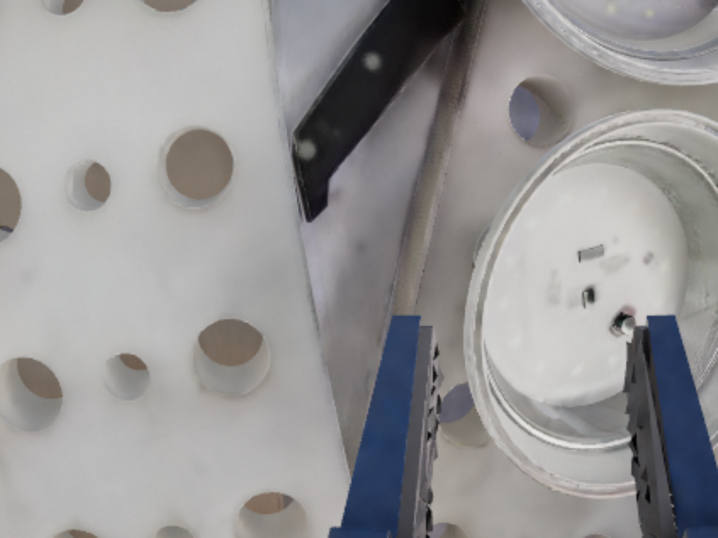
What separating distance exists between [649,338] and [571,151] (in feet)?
0.338

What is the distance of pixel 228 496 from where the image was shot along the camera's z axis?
10.69 inches

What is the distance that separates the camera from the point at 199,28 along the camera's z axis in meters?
0.249

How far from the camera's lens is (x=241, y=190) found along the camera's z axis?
0.259 m

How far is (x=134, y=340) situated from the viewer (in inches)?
10.21

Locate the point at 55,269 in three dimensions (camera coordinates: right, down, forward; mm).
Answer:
(-97, 1, 252)

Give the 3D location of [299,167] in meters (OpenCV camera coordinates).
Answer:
(-0.023, -0.039, 0.319)

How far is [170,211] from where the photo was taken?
256 mm

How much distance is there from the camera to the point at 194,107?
25.3cm

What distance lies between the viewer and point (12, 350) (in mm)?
253

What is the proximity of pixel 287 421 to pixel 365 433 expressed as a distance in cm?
16.5

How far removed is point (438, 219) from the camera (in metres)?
0.308

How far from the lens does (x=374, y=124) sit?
321 mm

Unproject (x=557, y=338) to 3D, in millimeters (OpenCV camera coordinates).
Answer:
(63, 23, 258)

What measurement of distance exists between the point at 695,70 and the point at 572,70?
3.54 inches
